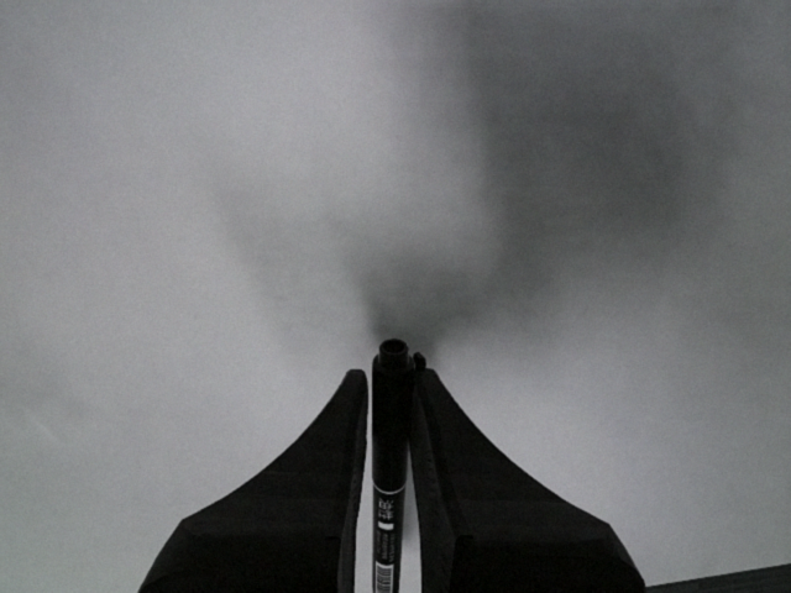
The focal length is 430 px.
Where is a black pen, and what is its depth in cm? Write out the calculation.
Location: (392, 551)
Edges: (372, 536), (402, 538)
Apparent size = √((402 - 372)² + (538 - 536)²) = 30 px
True size ≈ 1.0 cm
Distance from the camera = focal length · true size / apparent size = 430 · 1.0 / 30 = 14.3 cm
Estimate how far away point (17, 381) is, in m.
0.16
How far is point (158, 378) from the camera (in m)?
0.16
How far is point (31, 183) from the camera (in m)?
0.12
